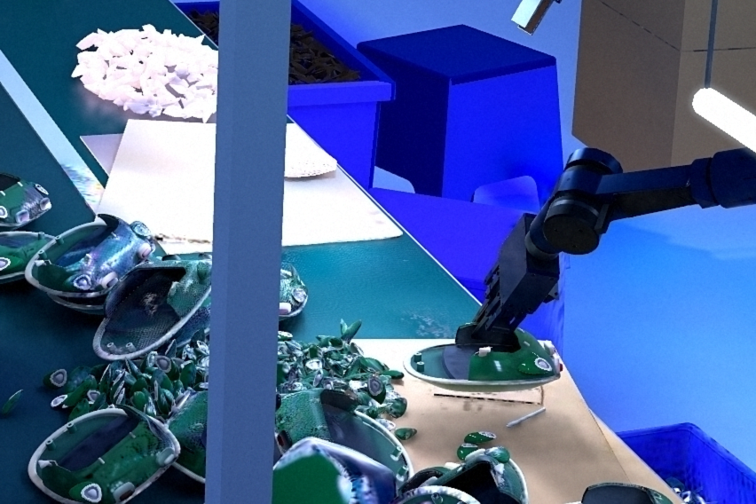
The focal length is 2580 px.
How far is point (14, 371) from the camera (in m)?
3.103
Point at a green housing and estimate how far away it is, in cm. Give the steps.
Position in the image: (503, 369)
Edge pixels: (404, 357), (554, 357)
Apparent size = 554 - 404 = 150 px
True size ≈ 17.5 cm
Distance from the camera = focal length * true size / apparent size = 2580 * 17.5 / 150 = 301.0 cm
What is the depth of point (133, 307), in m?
3.130
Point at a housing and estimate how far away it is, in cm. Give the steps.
Position in the image: (106, 446)
Edge pixels: (51, 496), (155, 418)
Apparent size = sqrt((155 - 51)^2 + (496 - 418)^2) = 130 px
True size ≈ 13.9 cm
Distance from the camera = focal length * true size / apparent size = 2580 * 13.9 / 130 = 275.9 cm
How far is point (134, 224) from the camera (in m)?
3.261
